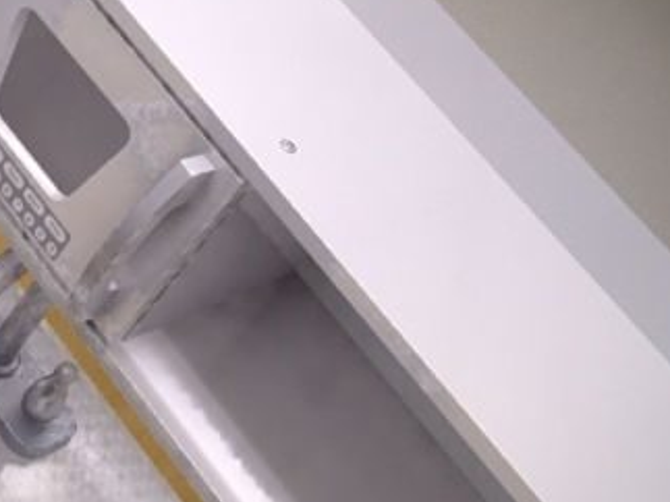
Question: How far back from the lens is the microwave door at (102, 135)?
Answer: Around 65.1 cm

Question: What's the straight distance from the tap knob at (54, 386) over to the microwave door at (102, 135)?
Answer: Around 26.1 cm

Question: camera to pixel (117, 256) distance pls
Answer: Around 61.2 cm

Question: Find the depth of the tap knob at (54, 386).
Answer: Around 85.3 cm

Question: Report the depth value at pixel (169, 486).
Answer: Around 156.9 cm

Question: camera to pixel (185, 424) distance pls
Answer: Around 66.9 cm

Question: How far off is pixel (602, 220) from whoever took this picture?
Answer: Around 161.6 cm

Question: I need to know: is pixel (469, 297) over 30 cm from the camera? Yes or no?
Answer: Yes

